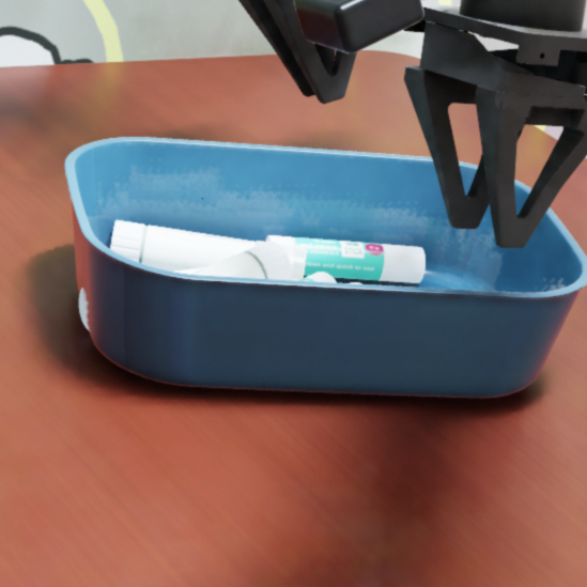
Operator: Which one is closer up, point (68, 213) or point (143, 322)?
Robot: point (143, 322)
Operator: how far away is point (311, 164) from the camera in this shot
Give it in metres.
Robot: ~1.070 m
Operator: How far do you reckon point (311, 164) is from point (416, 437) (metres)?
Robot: ~0.188 m
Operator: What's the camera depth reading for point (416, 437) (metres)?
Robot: ~0.942 m
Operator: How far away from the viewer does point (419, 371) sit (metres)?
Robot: ~0.962 m
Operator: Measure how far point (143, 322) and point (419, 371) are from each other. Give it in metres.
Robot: ~0.130 m
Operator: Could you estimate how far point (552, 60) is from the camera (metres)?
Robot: ~0.917 m
